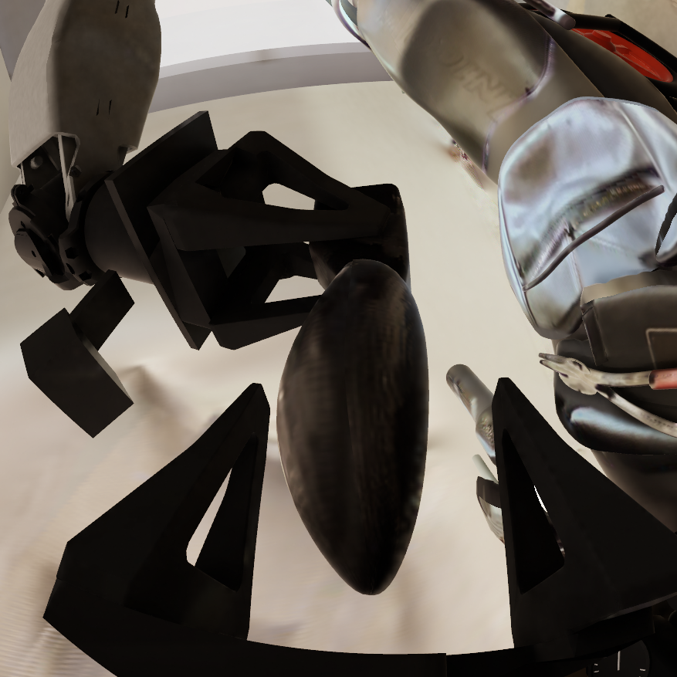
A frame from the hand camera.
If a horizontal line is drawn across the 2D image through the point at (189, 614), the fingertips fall above it.
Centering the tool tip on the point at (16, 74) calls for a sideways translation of 26 cm left.
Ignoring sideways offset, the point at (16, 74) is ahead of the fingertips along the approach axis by 15 cm.
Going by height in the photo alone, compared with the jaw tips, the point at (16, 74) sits higher.
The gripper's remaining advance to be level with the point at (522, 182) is 39 cm.
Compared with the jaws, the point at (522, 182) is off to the right.
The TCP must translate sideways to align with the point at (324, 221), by 2 cm left.
